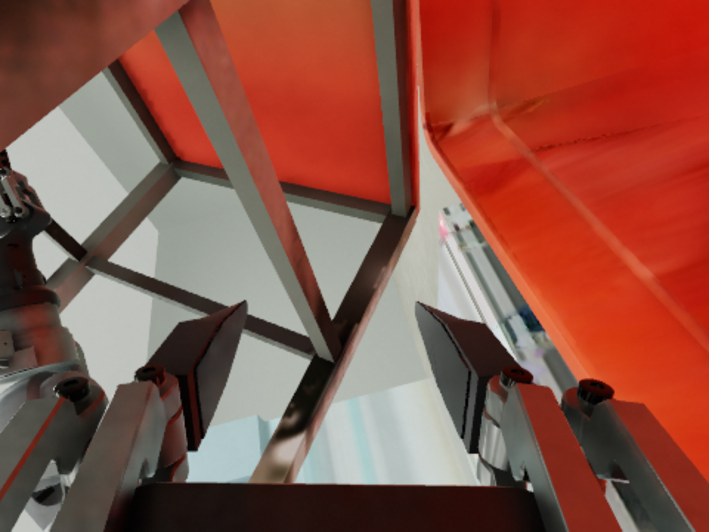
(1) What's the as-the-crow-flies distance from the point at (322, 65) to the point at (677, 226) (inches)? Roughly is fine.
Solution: 12 inches
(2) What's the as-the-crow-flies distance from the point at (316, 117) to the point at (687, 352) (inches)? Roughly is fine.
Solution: 14 inches
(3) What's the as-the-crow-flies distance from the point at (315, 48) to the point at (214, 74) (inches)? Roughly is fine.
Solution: 9 inches
